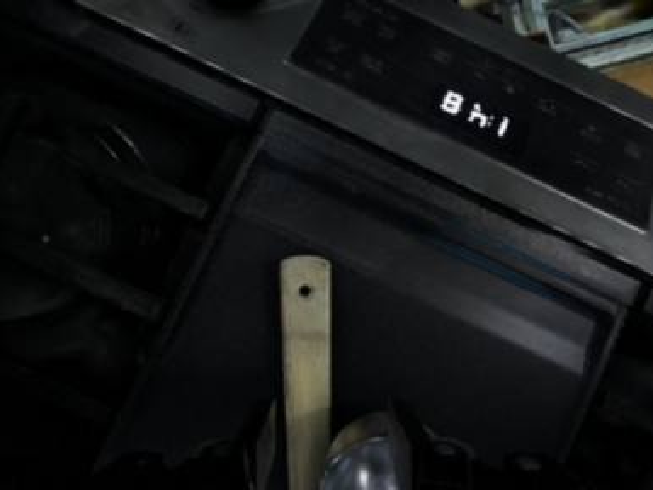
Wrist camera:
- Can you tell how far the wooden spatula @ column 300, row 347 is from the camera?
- 19.6 centimeters
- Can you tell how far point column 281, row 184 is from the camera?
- 21.4 centimeters
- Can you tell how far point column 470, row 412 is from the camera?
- 20.9 centimeters
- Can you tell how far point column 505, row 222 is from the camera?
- 21.0 centimeters
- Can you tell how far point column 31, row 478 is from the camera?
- 20.5 centimeters
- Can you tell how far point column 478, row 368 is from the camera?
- 21.1 centimeters
